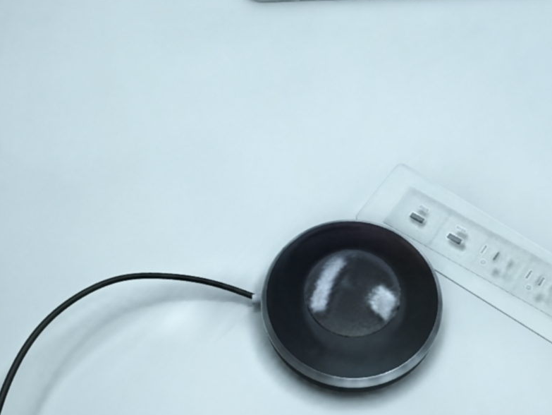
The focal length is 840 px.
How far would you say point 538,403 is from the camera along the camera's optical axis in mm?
614

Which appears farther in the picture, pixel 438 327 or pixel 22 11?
pixel 22 11

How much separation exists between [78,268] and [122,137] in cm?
13.2

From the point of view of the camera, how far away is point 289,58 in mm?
797

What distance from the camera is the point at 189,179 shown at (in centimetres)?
72.9

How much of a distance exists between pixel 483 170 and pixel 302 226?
0.167 metres

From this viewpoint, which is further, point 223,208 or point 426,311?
point 223,208

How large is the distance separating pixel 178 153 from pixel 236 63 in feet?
0.371

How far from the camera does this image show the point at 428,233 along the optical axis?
0.690 m

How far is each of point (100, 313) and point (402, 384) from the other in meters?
0.240

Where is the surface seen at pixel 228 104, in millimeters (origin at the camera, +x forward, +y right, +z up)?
(770, -44, 94)

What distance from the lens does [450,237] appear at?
687mm

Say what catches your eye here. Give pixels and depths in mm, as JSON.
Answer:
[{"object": "black round conference microphone", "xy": [321, 290], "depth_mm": 629}]

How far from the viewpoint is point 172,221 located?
70.8 centimetres

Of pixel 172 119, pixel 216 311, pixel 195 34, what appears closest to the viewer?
pixel 216 311

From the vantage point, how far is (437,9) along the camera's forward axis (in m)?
0.824

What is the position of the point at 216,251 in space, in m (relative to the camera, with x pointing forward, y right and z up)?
(0.691, -0.049, -0.036)

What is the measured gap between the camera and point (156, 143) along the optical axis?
29.55 inches
